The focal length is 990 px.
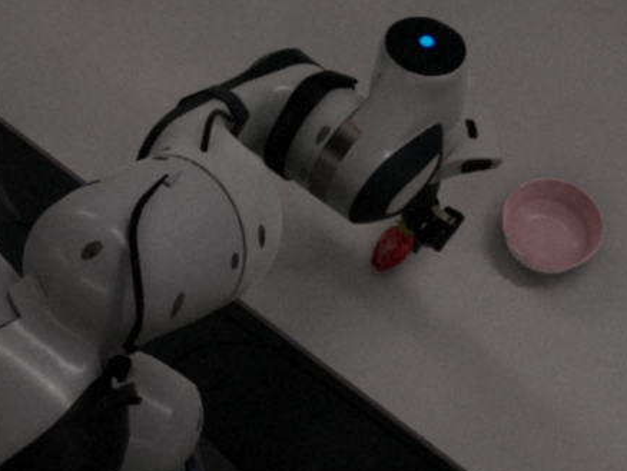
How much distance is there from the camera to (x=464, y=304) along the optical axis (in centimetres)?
117.5

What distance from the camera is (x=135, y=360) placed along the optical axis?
0.880 metres

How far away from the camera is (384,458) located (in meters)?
1.858

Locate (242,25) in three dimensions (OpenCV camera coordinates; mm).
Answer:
(-98, -290, 1351)

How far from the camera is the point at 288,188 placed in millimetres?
1242

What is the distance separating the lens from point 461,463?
1.095m

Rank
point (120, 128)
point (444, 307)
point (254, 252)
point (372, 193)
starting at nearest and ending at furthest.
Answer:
point (254, 252) → point (372, 193) → point (444, 307) → point (120, 128)

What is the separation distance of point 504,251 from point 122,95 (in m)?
0.536

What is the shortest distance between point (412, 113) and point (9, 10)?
2.547 ft

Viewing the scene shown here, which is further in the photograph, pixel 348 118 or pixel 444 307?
pixel 444 307

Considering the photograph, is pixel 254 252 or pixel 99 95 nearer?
pixel 254 252

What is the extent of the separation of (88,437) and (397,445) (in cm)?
137.9

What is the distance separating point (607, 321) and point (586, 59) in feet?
1.222

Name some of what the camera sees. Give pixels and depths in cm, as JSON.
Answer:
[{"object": "pink bowl", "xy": [554, 224], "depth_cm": 121.7}]

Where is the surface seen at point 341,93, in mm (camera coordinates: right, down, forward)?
(24, -121, 840)

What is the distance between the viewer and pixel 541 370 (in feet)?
3.742

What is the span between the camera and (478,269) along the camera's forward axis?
119.4 centimetres

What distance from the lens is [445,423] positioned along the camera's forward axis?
1.114 meters
